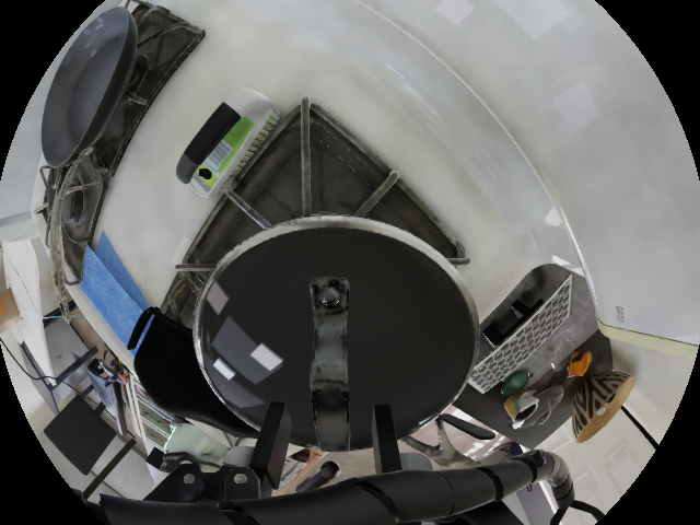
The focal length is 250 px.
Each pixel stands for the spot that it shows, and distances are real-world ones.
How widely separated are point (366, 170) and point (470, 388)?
55.3 centimetres

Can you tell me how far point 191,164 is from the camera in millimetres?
146

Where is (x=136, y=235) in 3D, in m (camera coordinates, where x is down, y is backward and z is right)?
(-0.034, -0.230, -0.271)

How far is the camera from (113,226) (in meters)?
0.226

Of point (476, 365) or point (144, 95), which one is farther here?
point (476, 365)

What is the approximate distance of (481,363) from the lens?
38.9cm

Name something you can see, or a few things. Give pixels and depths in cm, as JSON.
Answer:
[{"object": "scrub brush", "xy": [228, 141], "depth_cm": 17.7}, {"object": "burner grate", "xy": [463, 260], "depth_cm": 20.1}, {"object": "calibration checkerboard", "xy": [548, 315], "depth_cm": 38.8}, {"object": "patterned bowl", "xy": [590, 404], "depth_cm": 41.6}, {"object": "blue towel", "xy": [123, 306], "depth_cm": 24.6}]

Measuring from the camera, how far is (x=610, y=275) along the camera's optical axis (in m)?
0.081

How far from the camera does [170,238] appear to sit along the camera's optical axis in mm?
232

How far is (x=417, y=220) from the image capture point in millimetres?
233

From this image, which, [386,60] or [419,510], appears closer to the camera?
[419,510]

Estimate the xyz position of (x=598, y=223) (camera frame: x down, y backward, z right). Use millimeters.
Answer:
(-18, -72, 115)

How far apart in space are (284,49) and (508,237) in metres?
0.308

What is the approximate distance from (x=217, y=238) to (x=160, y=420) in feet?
2.222

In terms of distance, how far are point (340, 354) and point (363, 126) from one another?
198 millimetres

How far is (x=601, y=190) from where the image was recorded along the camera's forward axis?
61 millimetres

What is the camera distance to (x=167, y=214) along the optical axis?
0.225 metres
